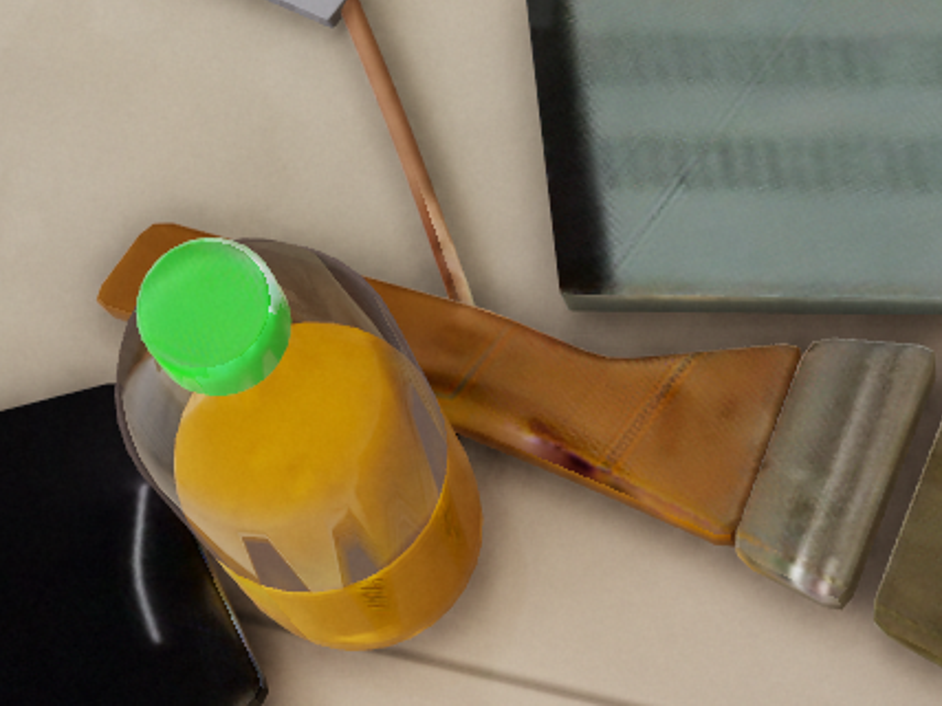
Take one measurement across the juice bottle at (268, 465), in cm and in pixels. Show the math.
Real span ~ 6.4 cm
Edges: (193, 531), (407, 345)
Span in pixels = sqrt((407 - 193)**2 + (531 - 345)**2) = 284 px
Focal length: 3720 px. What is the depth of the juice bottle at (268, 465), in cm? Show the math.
Distance = focal length * real span / span in pixels = 3720 * 6.4 / 284 = 83.8 cm
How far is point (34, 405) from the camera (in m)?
0.972
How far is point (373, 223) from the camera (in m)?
0.980
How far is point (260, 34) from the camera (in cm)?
100.3
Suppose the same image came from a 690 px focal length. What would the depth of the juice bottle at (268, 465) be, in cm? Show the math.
Distance = focal length * real span / span in pixels = 690 * 6.4 / 284 = 15.5 cm
